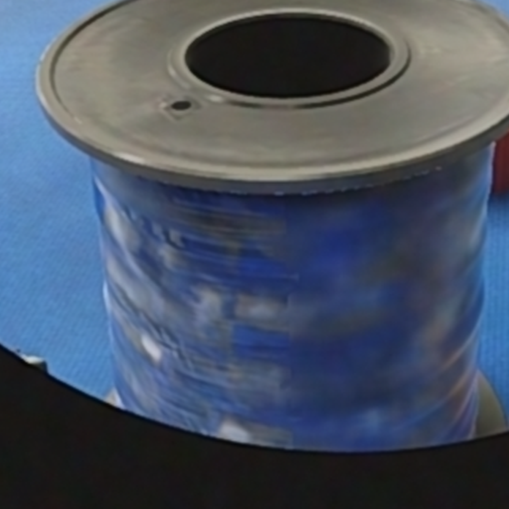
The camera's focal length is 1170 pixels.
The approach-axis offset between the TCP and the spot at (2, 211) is 0.143 m.
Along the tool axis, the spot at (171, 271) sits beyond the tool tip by 0.016 m.
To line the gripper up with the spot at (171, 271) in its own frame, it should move 0.018 m left and 0.012 m up.
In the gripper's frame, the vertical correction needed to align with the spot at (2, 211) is 0.017 m down.
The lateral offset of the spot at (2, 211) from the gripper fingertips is 0.081 m left.
